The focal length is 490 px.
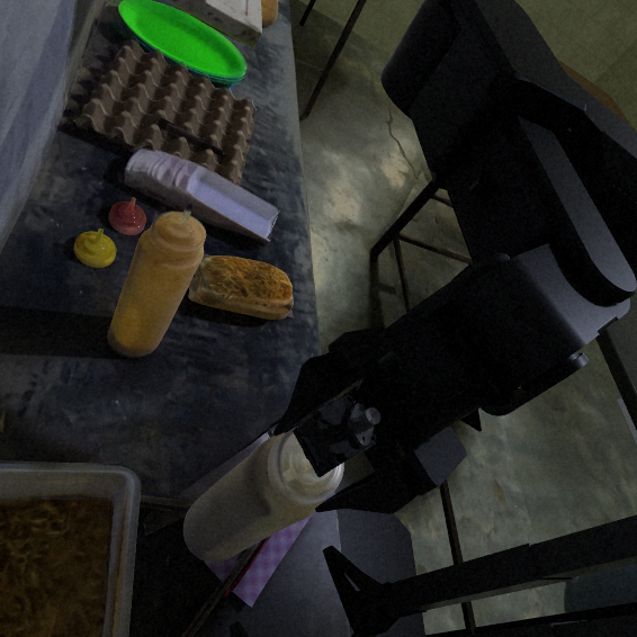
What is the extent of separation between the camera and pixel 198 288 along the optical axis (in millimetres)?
753

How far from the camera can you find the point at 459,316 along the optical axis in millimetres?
267

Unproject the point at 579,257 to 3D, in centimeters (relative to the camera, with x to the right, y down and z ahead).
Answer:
(14.9, -3.5, 27.4)

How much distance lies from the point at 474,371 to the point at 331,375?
0.300 feet

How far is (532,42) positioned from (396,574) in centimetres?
132.3

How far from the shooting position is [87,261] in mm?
721

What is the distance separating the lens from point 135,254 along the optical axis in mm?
553

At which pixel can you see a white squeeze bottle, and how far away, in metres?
(240, 503), 0.377 metres

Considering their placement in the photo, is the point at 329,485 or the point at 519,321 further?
the point at 329,485

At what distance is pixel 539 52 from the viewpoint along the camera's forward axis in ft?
1.190

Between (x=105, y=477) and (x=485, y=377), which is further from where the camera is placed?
(x=105, y=477)

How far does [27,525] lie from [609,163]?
635mm

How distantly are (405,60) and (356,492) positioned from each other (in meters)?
0.355

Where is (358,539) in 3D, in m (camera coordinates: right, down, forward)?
(0.109, 0.588, 1.342)

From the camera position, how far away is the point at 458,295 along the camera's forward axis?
262 mm

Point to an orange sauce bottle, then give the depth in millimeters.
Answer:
(137, 301), 589 millimeters

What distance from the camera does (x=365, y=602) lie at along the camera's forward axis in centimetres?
45.5

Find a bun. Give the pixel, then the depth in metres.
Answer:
(272,285), 0.798 metres

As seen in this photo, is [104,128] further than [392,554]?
No

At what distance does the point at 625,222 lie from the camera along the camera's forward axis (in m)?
0.412
